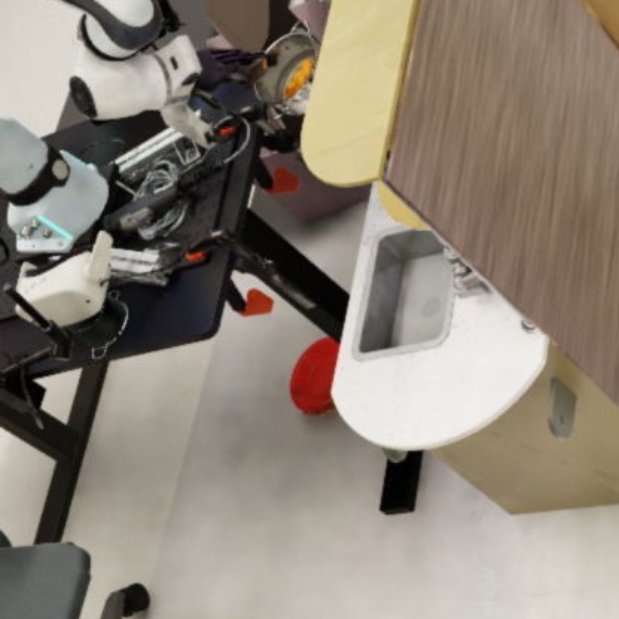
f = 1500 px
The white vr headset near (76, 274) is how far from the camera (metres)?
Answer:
Approximately 2.48 meters.
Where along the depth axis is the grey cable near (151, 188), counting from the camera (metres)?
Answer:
2.70 meters, roughly.
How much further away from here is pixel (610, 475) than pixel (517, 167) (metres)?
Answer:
Around 0.36 meters, I think.
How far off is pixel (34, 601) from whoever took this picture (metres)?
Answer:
Close to 2.71 meters.
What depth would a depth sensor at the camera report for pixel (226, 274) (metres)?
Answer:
Roughly 2.49 meters from the viewpoint.
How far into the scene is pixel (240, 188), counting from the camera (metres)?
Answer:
About 2.57 meters.
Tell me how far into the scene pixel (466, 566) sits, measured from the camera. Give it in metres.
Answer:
About 2.78 meters.
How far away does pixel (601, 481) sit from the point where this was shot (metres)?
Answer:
2.57 meters or so.
